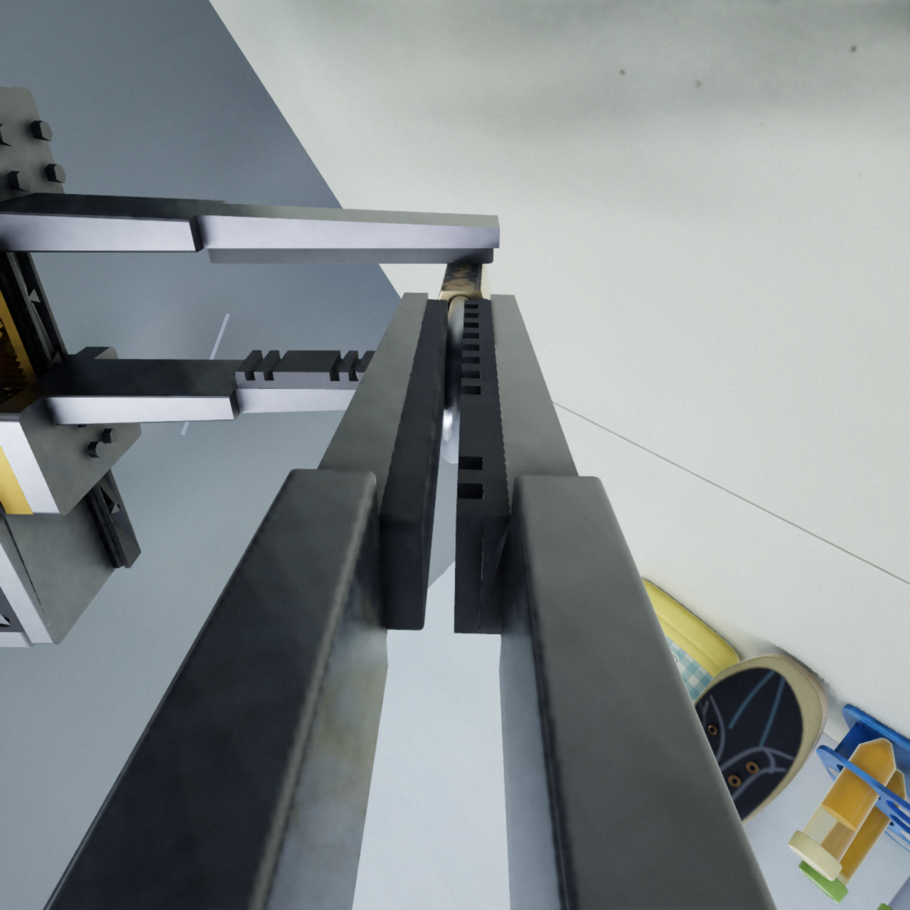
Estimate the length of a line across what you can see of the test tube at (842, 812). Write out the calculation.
Real size ≈ 6.0 cm
Edge pixels: (820, 845), (864, 780)
Size in pixels = √((864 − 820)² + (845 − 780)²) = 78 px
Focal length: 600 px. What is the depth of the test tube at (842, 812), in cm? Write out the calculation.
Distance from the camera = focal length × real size ÷ size in pixels = 600 × 6.0 ÷ 78 = 46.2 cm
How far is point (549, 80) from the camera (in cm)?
24.7
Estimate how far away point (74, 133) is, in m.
1.549
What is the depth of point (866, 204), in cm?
18.5
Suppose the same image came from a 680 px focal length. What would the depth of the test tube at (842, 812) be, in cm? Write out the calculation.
Distance from the camera = focal length × real size ÷ size in pixels = 680 × 6.0 ÷ 78 = 52.3 cm
